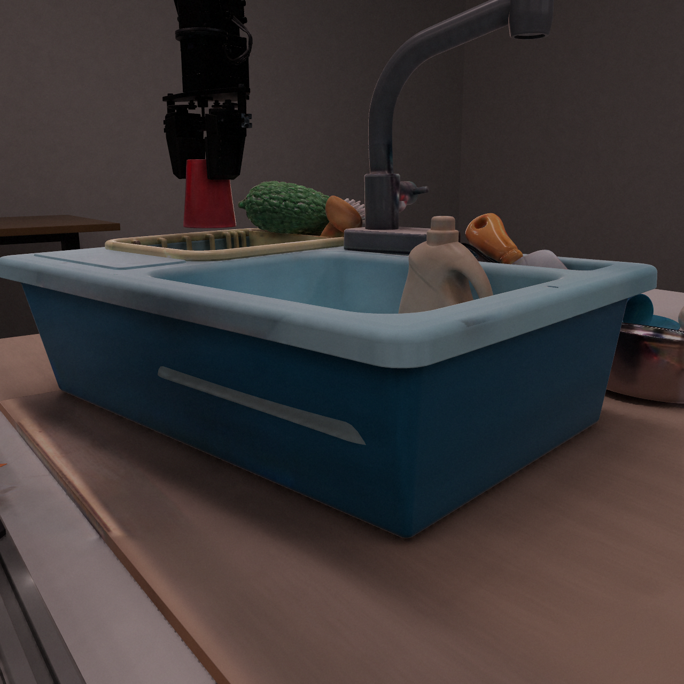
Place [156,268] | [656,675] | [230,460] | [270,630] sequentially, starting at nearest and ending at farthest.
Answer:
1. [656,675]
2. [270,630]
3. [230,460]
4. [156,268]

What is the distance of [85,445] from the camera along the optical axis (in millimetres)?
448

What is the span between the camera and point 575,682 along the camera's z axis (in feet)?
0.781

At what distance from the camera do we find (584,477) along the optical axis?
39.7 cm

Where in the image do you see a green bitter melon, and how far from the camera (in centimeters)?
(301, 212), 60.5 centimeters

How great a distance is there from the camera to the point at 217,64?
536mm

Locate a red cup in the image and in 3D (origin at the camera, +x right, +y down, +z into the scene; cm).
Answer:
(217, 201), at (-9.8, -11.1, 55.2)

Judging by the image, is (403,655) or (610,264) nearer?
(403,655)

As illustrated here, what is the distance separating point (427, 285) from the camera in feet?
1.351

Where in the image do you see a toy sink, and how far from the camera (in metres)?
(299, 349), 0.324 metres

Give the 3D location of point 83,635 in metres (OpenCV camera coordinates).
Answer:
(-0.102, 0.116, 0.276)

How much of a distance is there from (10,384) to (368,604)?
0.419 meters

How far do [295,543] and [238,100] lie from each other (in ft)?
1.111

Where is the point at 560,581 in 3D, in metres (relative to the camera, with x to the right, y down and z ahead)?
(0.093, 0.102, 0.297)

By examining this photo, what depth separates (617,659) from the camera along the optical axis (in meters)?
0.249

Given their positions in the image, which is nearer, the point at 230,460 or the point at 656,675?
the point at 656,675

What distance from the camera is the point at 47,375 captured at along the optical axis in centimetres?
60.3

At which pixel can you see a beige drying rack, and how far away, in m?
[260,244], 0.655 m

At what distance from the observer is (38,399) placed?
0.540 m

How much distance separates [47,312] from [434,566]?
1.141ft

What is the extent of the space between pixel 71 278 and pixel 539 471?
307 mm
